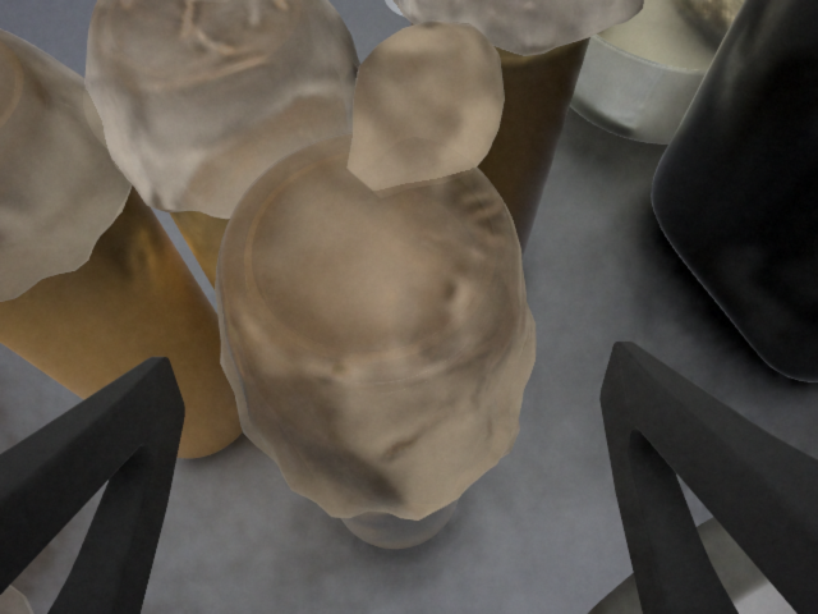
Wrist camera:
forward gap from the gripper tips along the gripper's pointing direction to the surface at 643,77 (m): 0.227
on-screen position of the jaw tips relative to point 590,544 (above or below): above
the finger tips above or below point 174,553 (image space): above
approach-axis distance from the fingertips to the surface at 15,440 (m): 0.100
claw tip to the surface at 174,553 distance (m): 0.193
